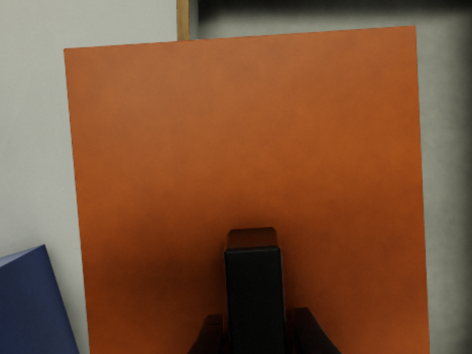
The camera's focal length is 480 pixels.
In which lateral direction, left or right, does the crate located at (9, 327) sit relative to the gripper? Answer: left
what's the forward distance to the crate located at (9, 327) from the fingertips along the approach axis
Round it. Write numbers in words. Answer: seven centimetres
